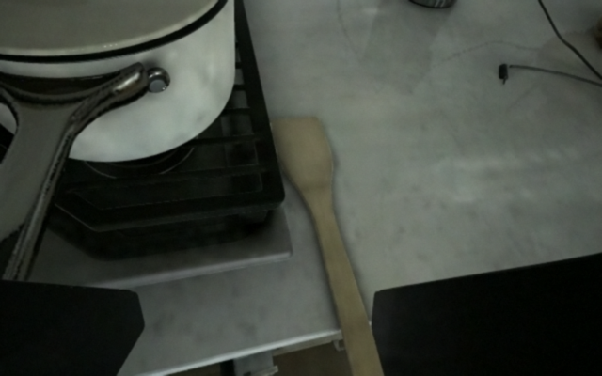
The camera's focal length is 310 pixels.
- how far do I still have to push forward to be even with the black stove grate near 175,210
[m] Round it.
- Still 0.16 meters.
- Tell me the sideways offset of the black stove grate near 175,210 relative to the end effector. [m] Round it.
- Around 0.09 meters to the left.
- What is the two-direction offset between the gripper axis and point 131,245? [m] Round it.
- The in-plane displacement from the gripper axis to point 131,245 amounts to 0.14 meters to the left and 0.09 meters down.
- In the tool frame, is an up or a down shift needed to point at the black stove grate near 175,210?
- The gripper should go down.
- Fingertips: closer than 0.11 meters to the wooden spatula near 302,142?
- Nope
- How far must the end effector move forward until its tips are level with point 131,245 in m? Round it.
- Around 0.17 meters to go.
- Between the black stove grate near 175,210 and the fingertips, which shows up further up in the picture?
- The black stove grate near 175,210 is further up in the picture.
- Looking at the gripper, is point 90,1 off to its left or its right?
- Confirmed: left.
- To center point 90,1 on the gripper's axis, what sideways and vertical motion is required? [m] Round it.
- It's 0.11 meters to the left and 0.09 meters up in the gripper's frame.
